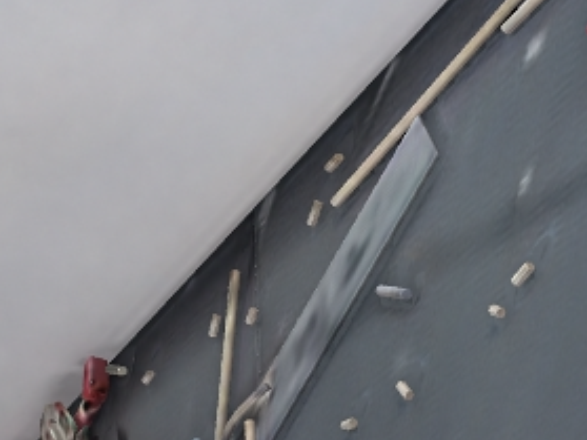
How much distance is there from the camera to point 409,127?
0.941m

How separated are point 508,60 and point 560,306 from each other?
0.125 meters

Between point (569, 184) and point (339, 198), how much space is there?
0.177 meters

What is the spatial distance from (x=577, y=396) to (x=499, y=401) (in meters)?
0.051

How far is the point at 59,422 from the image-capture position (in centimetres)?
116.5

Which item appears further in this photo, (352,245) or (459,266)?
(352,245)

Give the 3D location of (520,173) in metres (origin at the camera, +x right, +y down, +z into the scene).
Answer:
(0.089, -0.018, 0.850)

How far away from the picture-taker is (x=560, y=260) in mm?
810

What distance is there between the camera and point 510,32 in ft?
2.889

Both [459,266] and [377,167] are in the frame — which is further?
[377,167]

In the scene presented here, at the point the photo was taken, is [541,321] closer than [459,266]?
Yes

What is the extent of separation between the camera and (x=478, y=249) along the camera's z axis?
2.835 ft

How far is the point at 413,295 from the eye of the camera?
2.958 ft

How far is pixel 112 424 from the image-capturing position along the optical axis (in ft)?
3.778

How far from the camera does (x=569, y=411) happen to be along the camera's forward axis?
2.561 feet

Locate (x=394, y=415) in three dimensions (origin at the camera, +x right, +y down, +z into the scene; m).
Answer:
(0.041, 0.080, 0.891)

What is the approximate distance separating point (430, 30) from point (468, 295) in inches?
5.51
